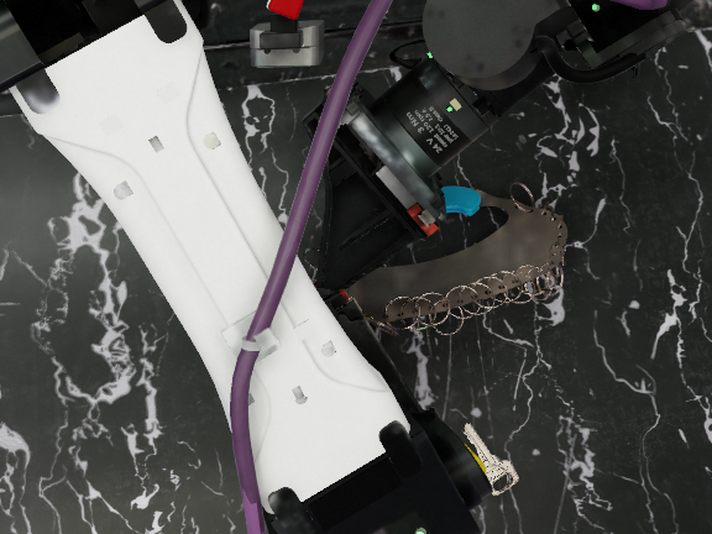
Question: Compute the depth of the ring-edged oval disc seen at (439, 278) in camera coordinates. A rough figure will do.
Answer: 67 cm

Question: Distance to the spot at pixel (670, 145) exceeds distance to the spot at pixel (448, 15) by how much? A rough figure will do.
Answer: 23 cm

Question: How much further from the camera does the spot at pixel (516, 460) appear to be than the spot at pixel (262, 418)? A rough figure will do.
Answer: 35 cm

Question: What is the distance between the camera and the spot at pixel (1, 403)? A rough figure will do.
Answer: 71 cm

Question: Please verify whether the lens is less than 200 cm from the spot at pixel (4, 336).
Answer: yes

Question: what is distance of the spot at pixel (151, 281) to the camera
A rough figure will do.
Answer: 73 cm

